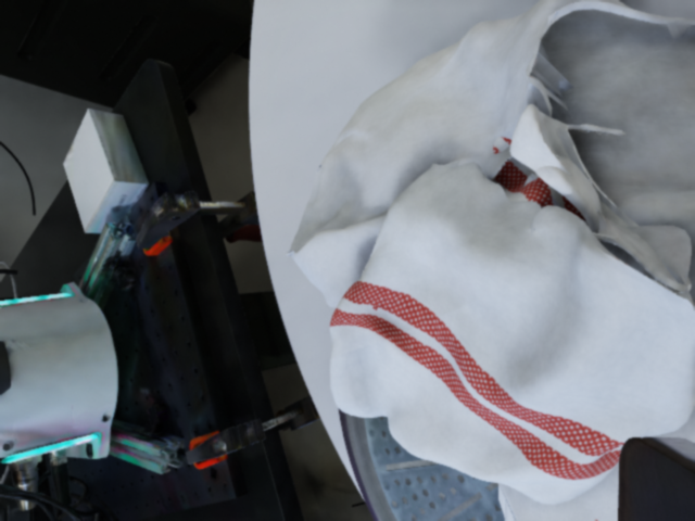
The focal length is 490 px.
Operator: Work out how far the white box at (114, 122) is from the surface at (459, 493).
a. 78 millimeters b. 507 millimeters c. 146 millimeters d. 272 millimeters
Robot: b
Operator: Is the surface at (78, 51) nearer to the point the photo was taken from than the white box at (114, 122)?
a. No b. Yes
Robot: a
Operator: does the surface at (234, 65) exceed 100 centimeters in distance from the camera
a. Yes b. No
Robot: a
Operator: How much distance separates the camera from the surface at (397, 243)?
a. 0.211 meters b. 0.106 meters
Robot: a
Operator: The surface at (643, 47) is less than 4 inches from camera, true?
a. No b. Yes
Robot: a
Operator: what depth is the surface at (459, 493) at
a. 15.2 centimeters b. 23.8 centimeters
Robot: b
